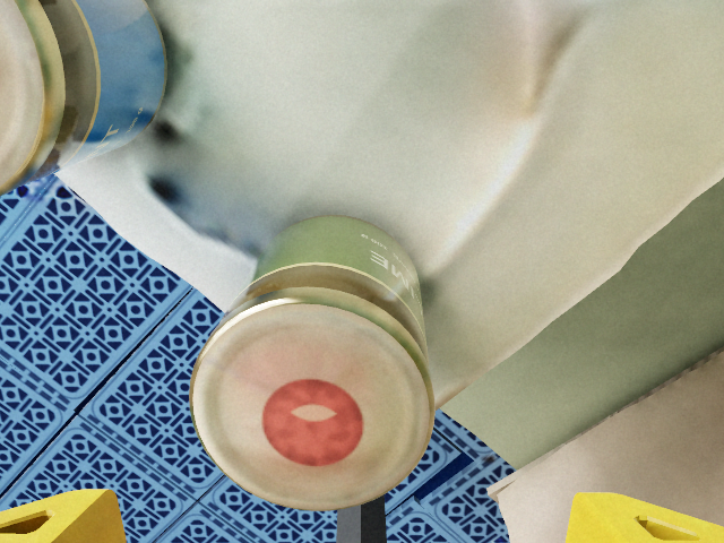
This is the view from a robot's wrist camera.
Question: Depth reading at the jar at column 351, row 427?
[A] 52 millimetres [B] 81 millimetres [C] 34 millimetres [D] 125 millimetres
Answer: [D] 125 millimetres

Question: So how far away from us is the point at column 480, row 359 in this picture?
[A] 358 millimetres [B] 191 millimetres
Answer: [B] 191 millimetres

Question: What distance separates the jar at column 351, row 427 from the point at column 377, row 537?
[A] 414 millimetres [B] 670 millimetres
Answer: [B] 670 millimetres

